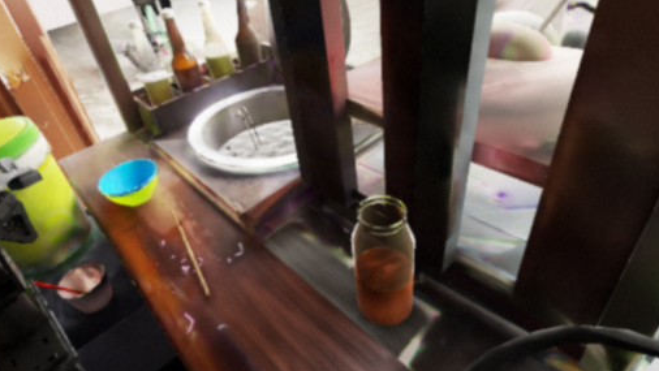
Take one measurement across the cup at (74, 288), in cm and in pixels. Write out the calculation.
Real size ≈ 8.8 cm
Endpoints: (68, 272), (83, 312)
Size in the image = √((83 − 68)² + (312 − 272)²) = 43 px
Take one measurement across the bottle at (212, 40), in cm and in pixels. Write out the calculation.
Real size ≈ 18.6 cm
Endpoints: (202, 9), (224, 76)
Size in the image = √((224 − 202)² + (76 − 9)²) = 71 px
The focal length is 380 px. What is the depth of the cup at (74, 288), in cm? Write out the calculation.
Distance from the camera = focal length × real size ÷ size in the image = 380 × 8.8 ÷ 43 = 77.8 cm
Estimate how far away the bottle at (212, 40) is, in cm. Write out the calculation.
Distance from the camera = focal length × real size ÷ size in the image = 380 × 18.6 ÷ 71 = 99.5 cm
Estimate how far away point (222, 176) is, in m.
0.806
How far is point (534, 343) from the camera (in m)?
0.151
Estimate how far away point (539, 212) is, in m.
0.374
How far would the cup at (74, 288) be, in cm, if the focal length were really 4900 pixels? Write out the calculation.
Distance from the camera = focal length × real size ÷ size in the image = 4900 × 8.8 ÷ 43 = 1002.8 cm
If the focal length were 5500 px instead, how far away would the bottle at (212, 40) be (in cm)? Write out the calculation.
Distance from the camera = focal length × real size ÷ size in the image = 5500 × 18.6 ÷ 71 = 1440.8 cm
